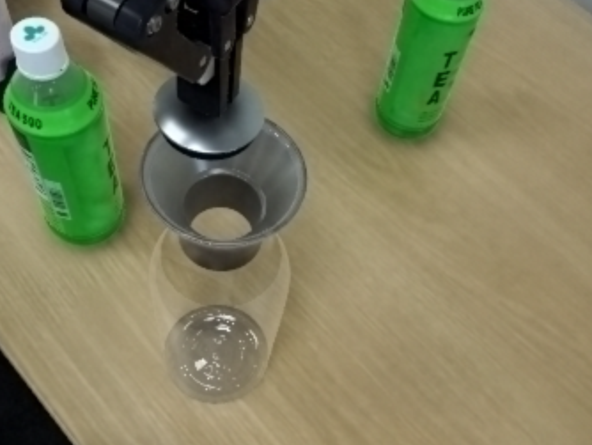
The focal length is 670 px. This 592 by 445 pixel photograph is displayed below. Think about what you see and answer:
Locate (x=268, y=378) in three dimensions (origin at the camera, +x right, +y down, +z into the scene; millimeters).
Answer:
(-22, 127, 540)

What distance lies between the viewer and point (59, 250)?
580 mm

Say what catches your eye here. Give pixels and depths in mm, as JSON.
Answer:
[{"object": "green bottle", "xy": [458, 11], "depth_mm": 564}, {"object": "small silver lid", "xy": [231, 140], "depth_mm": 301}, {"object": "clear plastic bottle", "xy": [236, 325], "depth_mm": 393}]

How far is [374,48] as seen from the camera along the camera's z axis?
756 millimetres

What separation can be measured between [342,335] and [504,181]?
0.798 feet

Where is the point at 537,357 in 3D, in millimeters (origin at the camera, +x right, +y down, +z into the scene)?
(210, 118, 578)

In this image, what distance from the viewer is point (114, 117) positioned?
0.66m

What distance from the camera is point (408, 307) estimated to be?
589 millimetres

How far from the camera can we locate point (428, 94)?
25.00 inches

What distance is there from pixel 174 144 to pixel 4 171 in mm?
375

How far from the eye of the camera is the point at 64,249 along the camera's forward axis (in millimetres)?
581

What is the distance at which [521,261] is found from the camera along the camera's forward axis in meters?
0.63

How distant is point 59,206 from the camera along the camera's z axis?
52.9cm

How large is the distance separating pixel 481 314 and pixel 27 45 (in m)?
0.42

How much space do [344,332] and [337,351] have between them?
0.76 inches
